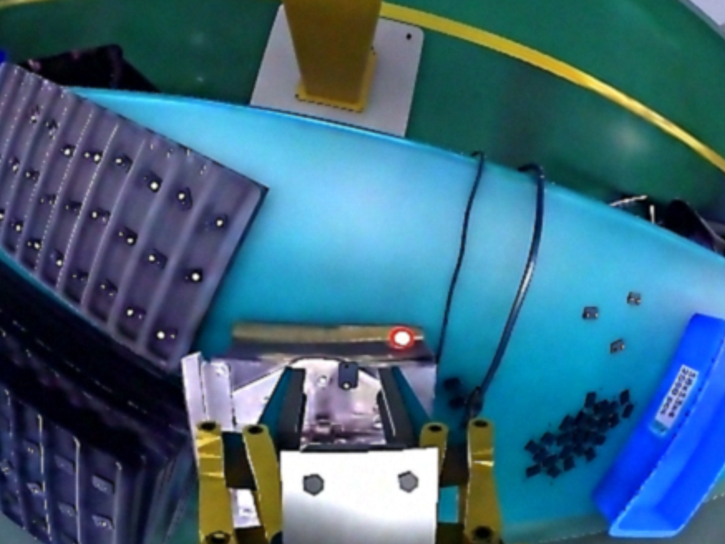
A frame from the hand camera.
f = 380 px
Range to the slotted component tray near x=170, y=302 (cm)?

29.8 cm

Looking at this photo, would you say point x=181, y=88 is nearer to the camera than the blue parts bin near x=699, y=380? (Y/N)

N

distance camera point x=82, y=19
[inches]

34.2 in

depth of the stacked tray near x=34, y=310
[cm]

26.3 cm

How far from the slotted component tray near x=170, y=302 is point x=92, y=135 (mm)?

176 mm

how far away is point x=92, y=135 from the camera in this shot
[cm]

26.9 cm

